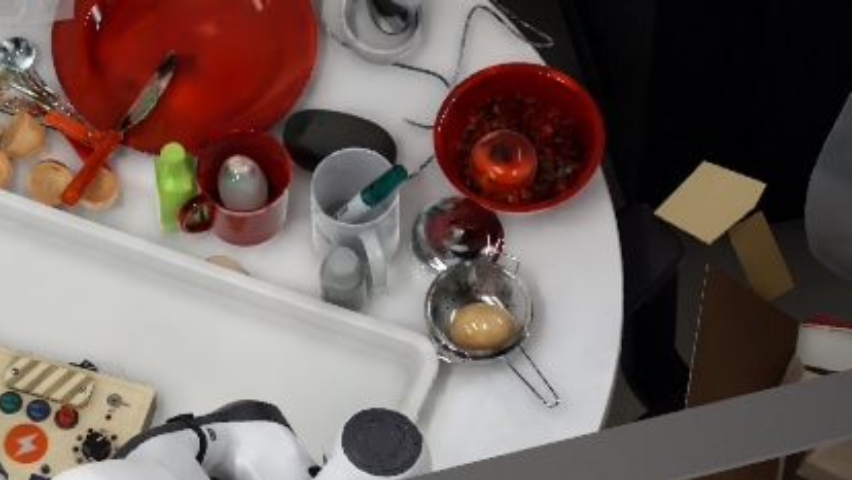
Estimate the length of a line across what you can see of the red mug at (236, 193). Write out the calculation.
Real span: about 11.1 cm
Edge pixels: (225, 242), (252, 130)
Apparent span = sqrt((252 - 225)^2 + (242 - 130)^2) = 115 px
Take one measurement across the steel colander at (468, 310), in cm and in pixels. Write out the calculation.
Real span: about 9.8 cm
Edge pixels: (428, 323), (528, 293)
Apparent span = sqrt((528 - 428)^2 + (323 - 293)^2) = 104 px
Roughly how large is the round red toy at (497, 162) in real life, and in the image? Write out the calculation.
Real span: about 6.4 cm
Edge pixels: (469, 162), (537, 162)
Apparent span = 537 - 469 = 68 px
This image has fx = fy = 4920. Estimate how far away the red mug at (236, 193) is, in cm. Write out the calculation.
Distance from the camera = focal length * real span / apparent span = 4920 * 11.1 / 115 = 474.9 cm
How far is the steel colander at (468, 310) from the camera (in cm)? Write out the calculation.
Distance from the camera = focal length * real span / apparent span = 4920 * 9.8 / 104 = 463.6 cm
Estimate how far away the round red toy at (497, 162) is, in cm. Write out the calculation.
Distance from the camera = focal length * real span / apparent span = 4920 * 6.4 / 68 = 463.1 cm
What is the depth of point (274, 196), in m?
4.699
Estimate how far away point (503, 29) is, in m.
4.774
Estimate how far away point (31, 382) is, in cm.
458.1
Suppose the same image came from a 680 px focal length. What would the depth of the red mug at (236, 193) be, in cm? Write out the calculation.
Distance from the camera = focal length * real span / apparent span = 680 * 11.1 / 115 = 65.6 cm
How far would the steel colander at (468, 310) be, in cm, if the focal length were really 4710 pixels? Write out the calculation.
Distance from the camera = focal length * real span / apparent span = 4710 * 9.8 / 104 = 443.8 cm
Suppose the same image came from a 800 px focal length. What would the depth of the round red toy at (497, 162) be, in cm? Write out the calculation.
Distance from the camera = focal length * real span / apparent span = 800 * 6.4 / 68 = 75.3 cm
